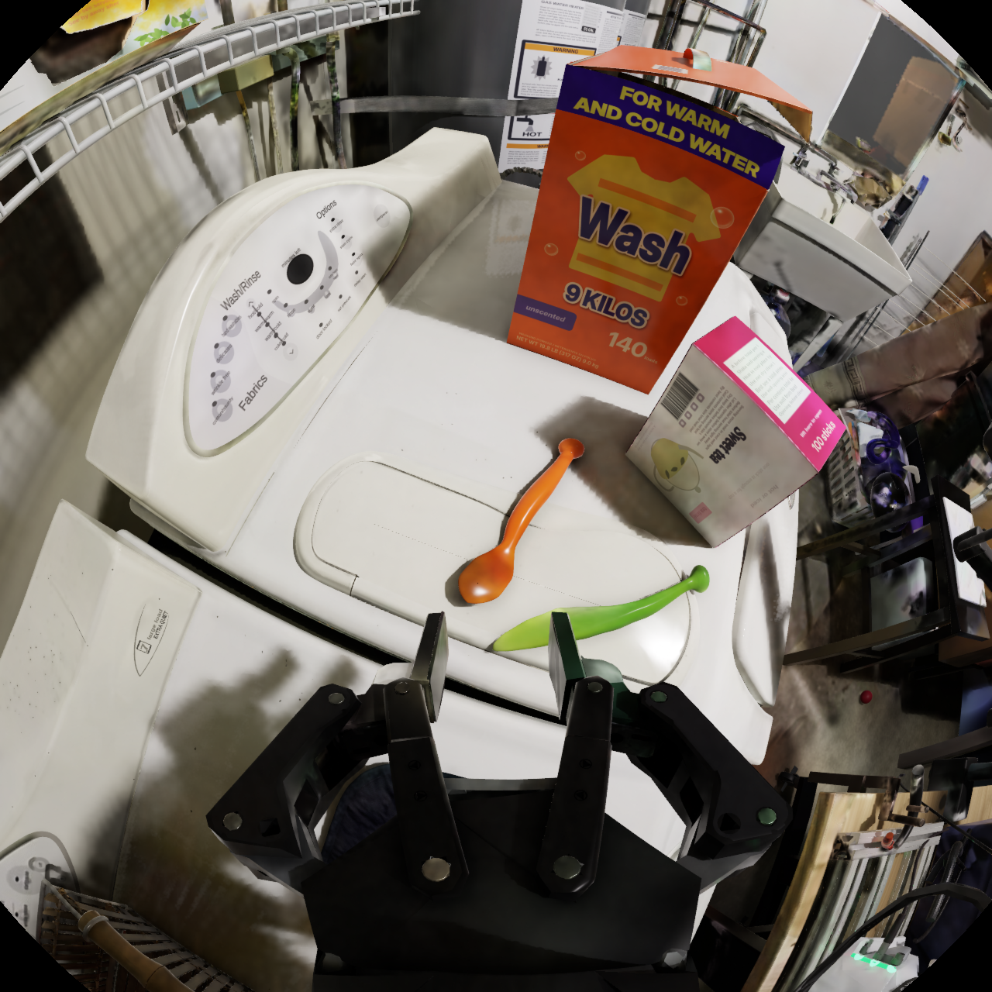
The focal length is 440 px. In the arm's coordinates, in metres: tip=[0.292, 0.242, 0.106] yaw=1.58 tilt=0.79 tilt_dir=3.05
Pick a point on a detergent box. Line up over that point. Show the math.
Detergent box: at (625, 177)
Going straight down, the gripper lands at: (475, 655)
Gap right in the image ≈ 0.085 m
Gap up in the image ≈ 0.280 m
Image right, in the arm's axes = (cos(yaw), sin(yaw)) = (cos(1.58), sin(1.58)) = (-0.009, 1.000)
Image up, in the arm's axes = (-sin(yaw), cos(yaw)) = (-1.000, -0.009)
Move = gap right · image right + gap up · image up = 0.085 · (-0.009, 1.000) + 0.280 · (-1.000, -0.009) = (-0.281, 0.082) m
Target = tip + move = (0.292, 0.242) + (-0.281, 0.082) = (0.011, 0.324) m
Length of the move = √((-0.281)² + 0.082²) = 0.293 m
Lined up already (within 0.02 m)? 0.293 ≥ 0.02, so no
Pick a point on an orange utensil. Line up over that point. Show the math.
Orange utensil: at (483, 568)
Going straight down, the gripper lands at: (475, 655)
Gap right in the image ≈ 0.004 m
Gap up in the image ≈ 0.060 m
Image right, in the arm's axes = (cos(yaw), sin(yaw)) = (cos(1.58), sin(1.58)) = (-0.009, 1.000)
Image up, in the arm's axes = (-sin(yaw), cos(yaw)) = (-1.000, -0.009)
Move = gap right · image right + gap up · image up = 0.004 · (-0.009, 1.000) + 0.060 · (-1.000, -0.009) = (-0.060, 0.003) m
Target = tip + move = (0.292, 0.242) + (-0.060, 0.003) = (0.232, 0.245) m
Length of the move = √((-0.060)² + 0.003²) = 0.060 m
Lined up already (within 0.02 m)? 0.060 ≥ 0.02, so no
